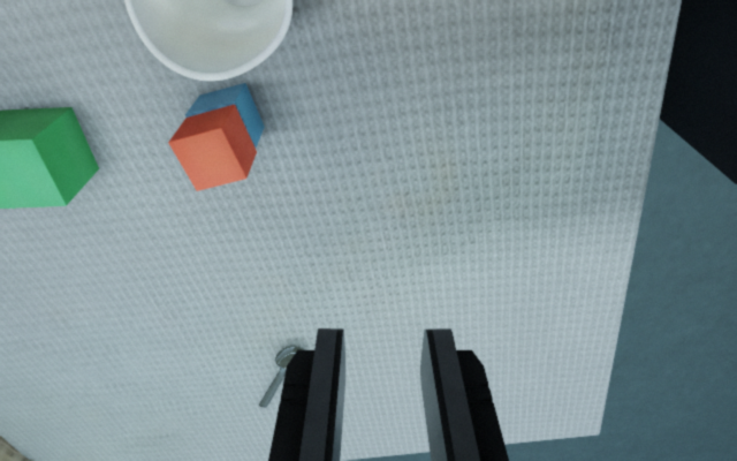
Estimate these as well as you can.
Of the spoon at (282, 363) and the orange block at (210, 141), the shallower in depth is the orange block.
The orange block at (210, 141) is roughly 4.8 centimeters across.
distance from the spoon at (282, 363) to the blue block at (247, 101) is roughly 29.4 centimeters
